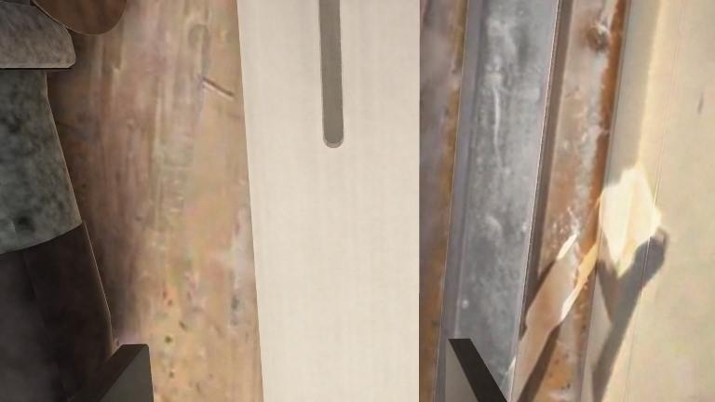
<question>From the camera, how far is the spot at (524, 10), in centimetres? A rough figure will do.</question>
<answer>Roughly 27 cm.</answer>
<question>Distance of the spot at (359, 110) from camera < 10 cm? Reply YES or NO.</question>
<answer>NO</answer>
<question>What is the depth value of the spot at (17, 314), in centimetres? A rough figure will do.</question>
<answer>The camera is 24 cm from the spot at (17, 314).</answer>
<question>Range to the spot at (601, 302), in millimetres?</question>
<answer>The camera is 302 mm from the spot at (601, 302).</answer>
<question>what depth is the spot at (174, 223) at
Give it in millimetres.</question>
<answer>Looks like 294 mm.</answer>
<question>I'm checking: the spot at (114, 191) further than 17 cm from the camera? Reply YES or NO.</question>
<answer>YES</answer>
